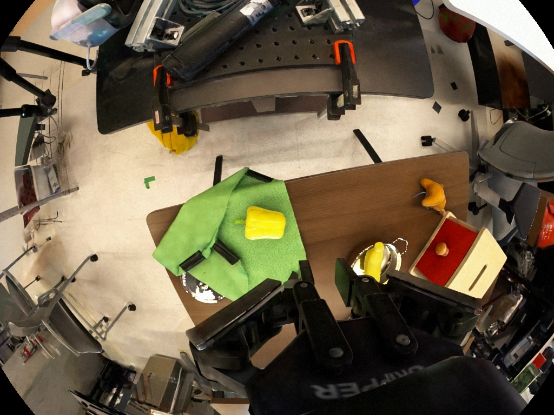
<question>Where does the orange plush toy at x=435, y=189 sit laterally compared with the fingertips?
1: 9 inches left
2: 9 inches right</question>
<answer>2</answer>
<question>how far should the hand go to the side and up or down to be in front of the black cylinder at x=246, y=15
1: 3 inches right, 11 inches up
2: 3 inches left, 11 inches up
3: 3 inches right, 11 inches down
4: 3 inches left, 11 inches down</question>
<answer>2</answer>
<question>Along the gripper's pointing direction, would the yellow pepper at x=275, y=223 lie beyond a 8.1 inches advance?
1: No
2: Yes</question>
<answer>1</answer>
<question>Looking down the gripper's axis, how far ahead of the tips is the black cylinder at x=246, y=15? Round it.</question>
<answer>3 inches</answer>
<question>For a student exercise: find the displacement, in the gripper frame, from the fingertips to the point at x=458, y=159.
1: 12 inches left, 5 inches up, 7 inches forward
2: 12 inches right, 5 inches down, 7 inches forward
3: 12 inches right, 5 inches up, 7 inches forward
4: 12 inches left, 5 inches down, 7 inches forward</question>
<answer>3</answer>
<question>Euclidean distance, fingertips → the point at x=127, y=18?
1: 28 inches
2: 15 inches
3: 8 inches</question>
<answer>2</answer>
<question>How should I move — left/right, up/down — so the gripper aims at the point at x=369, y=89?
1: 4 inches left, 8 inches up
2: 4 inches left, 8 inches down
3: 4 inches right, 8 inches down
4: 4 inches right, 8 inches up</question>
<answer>4</answer>
